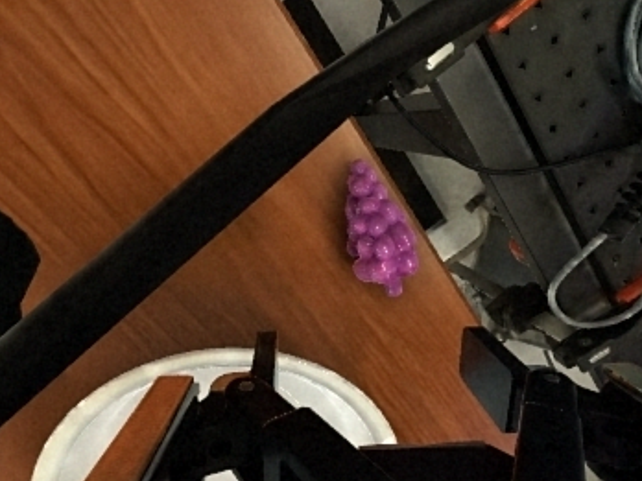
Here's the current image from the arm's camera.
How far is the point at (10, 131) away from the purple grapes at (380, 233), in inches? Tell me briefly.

~8.2 in

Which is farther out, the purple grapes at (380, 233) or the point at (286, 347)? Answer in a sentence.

It's the point at (286, 347).

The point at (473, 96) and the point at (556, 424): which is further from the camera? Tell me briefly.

The point at (473, 96), I'd say.

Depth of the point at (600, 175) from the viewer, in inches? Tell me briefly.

Depth: 13.4 in.

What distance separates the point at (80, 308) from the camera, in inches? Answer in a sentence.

It's roughly 1.3 in from the lens.

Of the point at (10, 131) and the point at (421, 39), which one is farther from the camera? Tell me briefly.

the point at (10, 131)

